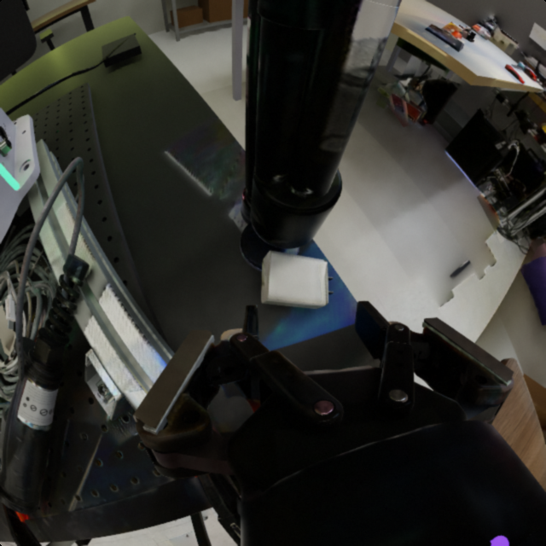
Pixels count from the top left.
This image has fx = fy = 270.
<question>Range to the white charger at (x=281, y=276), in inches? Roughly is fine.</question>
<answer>8 inches</answer>
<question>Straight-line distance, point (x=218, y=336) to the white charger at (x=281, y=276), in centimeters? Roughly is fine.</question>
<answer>7 centimeters</answer>
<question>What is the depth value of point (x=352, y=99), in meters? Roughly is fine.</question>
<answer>0.09 meters</answer>
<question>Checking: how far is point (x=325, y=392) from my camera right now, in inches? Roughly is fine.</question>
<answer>3 inches</answer>
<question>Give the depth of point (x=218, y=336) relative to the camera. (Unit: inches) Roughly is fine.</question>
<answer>8 inches</answer>
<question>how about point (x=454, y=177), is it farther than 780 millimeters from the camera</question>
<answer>yes</answer>
